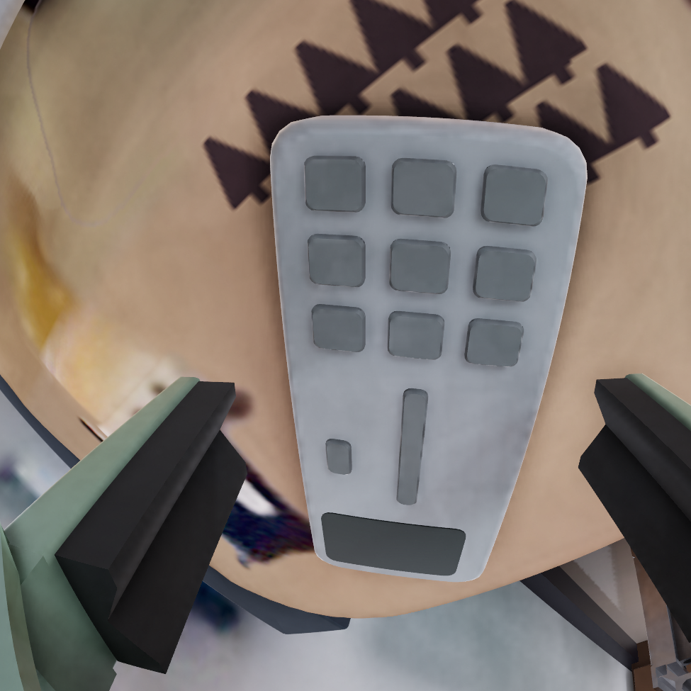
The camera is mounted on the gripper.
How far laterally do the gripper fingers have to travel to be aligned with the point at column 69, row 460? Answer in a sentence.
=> The horizontal offset in the image from the tool tip to the point at column 69, row 460 is 0.186 m to the left.
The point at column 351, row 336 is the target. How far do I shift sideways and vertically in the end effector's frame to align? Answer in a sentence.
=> The alignment correction needed for the point at column 351, row 336 in the tool frame is 0.014 m to the left and 0.014 m up.
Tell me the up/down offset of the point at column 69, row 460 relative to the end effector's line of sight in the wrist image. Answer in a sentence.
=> Measured in the wrist cam image, the point at column 69, row 460's vertical distance from the end effector's aim line is 0.090 m down.
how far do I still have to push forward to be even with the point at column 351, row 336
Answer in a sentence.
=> In the gripper's forward direction, the gap from the tips to the point at column 351, row 336 measures 0.006 m.
